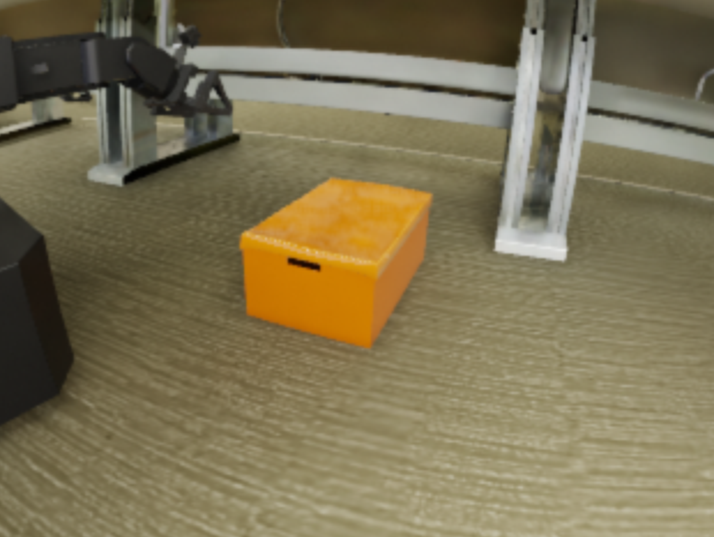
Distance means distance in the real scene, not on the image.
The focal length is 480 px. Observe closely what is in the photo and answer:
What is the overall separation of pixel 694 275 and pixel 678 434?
0.702 m

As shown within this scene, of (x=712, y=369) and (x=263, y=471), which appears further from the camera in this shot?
(x=712, y=369)

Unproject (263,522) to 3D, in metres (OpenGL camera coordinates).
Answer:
(-0.111, -0.295, -0.495)

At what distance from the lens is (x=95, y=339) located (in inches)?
30.10

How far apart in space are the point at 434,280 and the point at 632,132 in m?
0.726

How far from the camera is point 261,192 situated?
1.531 metres

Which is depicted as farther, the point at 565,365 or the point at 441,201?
the point at 441,201

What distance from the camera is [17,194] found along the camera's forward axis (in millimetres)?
1386

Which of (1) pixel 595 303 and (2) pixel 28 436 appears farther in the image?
(1) pixel 595 303

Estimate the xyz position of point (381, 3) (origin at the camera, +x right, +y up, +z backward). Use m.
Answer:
(0.065, 0.820, -1.318)

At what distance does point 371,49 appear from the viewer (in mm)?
1392

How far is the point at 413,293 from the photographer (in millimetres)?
991

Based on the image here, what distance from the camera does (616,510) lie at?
49.1 cm

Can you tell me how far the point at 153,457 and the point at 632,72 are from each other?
1.501 meters

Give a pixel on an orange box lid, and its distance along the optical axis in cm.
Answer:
[335, 231], 85.8 cm

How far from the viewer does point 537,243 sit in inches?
45.21

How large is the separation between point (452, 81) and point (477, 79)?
0.233 feet

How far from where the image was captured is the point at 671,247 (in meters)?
1.262
